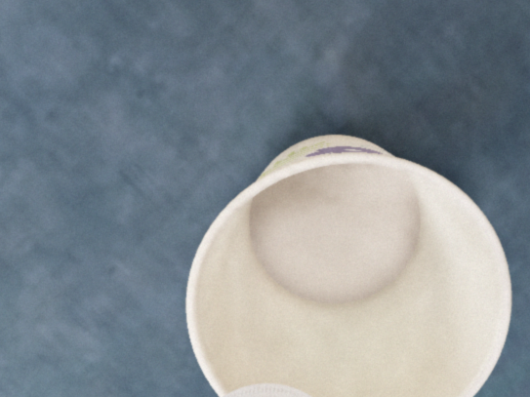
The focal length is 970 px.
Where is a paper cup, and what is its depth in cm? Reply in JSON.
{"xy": [355, 314], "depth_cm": 29.6}
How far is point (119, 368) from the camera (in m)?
0.32
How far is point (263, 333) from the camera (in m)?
0.27
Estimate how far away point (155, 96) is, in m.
0.29
